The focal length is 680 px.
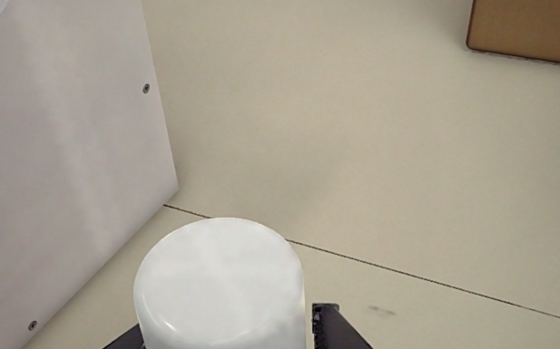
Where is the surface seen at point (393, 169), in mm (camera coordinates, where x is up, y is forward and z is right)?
(3, 345, 58)

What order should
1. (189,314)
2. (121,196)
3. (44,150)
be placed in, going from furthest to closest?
(121,196) → (44,150) → (189,314)

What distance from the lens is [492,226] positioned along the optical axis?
31.4 cm

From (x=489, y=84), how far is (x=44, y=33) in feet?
0.843

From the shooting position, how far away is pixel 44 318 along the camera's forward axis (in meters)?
0.282

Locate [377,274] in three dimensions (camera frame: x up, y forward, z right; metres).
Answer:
(-0.044, 0.297, 0.042)

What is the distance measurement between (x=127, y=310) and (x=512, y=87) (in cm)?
24.7

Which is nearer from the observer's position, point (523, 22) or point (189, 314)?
point (189, 314)

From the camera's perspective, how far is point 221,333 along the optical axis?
3.32 inches

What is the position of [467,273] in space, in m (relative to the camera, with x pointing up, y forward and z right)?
(-0.043, 0.295, 0.082)

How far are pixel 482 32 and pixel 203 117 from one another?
0.567 feet

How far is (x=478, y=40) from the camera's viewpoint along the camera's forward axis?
16.11 inches

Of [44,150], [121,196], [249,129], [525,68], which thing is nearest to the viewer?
[44,150]

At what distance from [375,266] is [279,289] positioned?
0.217 meters

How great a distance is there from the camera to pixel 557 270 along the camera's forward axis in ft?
0.964

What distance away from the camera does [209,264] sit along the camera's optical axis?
0.092 meters

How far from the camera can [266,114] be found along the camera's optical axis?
381 millimetres

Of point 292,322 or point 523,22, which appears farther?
point 523,22

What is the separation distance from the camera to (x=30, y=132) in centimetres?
24.2

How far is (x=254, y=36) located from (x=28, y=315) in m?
0.235

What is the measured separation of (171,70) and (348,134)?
4.78 inches

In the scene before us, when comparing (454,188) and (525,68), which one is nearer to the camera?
(454,188)

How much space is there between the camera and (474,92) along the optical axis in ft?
1.276
